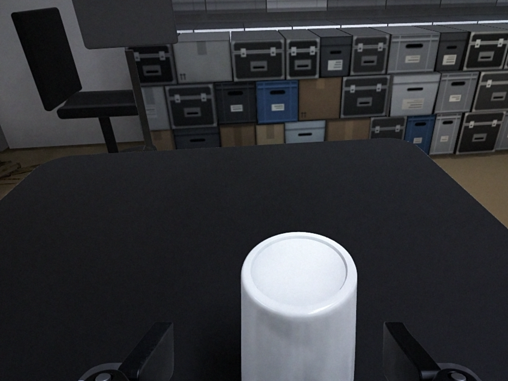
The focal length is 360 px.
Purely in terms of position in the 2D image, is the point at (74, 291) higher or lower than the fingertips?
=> In the 2D image, the point at (74, 291) appears higher than the fingertips.
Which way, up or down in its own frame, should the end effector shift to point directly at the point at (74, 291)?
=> In the tool frame, the vertical direction toward the point at (74, 291) is down.
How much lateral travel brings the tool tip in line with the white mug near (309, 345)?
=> To line the gripper up with the white mug near (309, 345), it needs to move 1.7 cm to the right.
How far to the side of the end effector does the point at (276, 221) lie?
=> In the left-right direction, the point at (276, 221) is displaced from the claw by 0.3 cm to the left.
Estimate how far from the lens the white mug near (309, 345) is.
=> In this image, the depth of the white mug near (309, 345) is roughly 19.3 cm.
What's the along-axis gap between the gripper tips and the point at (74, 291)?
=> Measured along the approach axis, the fingertips are short of the point at (74, 291) by 20.9 cm.
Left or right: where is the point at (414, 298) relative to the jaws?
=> The lateral correction needed for the point at (414, 298) is to the right.
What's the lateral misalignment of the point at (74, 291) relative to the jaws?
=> To be in line with the point at (74, 291), the fingertips should slide 21.0 cm to the left.
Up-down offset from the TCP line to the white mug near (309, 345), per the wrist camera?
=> In the gripper frame, the vertical correction needed to align with the white mug near (309, 345) is 2.3 cm down.
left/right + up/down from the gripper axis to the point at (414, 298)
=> To center the point at (414, 298) on the tool axis, the gripper moves 13.3 cm to the right and 5.7 cm down.
